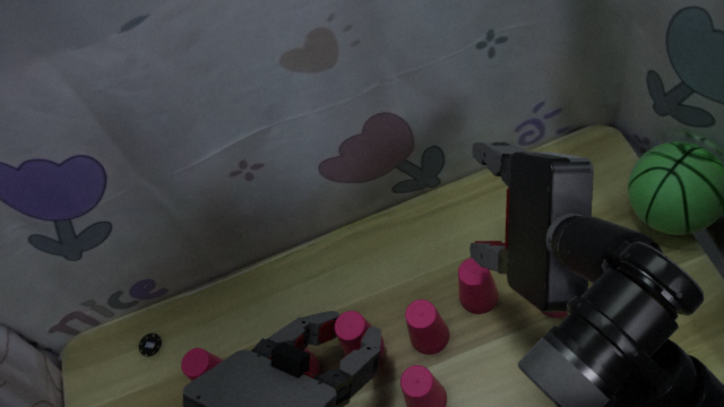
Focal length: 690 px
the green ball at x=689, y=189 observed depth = 918 millimetres
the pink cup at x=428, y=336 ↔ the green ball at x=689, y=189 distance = 399 millimetres
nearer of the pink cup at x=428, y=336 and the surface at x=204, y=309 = the pink cup at x=428, y=336
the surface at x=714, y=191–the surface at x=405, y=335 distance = 468 millimetres
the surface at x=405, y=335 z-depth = 1033 millimetres
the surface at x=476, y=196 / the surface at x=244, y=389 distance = 518 millimetres
